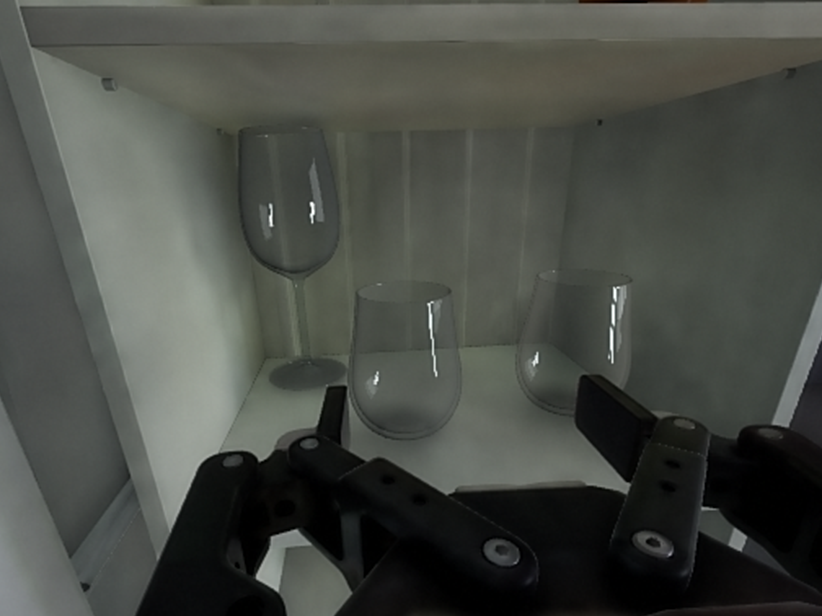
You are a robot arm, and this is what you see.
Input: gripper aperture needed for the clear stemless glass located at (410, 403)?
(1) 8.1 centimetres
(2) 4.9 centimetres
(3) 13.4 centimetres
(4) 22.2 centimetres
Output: (1)
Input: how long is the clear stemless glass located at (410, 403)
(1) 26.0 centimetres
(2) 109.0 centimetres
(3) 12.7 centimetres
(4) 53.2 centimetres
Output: (3)
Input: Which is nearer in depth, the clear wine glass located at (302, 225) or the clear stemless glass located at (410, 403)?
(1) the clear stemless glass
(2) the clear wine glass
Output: (1)
